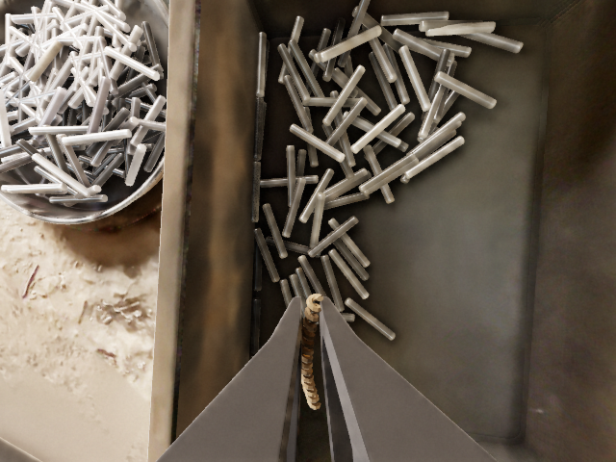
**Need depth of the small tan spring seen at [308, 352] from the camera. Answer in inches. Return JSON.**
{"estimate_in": 4.3}

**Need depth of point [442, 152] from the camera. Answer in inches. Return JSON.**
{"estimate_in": 9.2}

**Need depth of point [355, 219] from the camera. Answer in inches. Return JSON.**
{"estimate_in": 9.6}

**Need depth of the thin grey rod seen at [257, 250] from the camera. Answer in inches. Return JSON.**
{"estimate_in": 10.4}

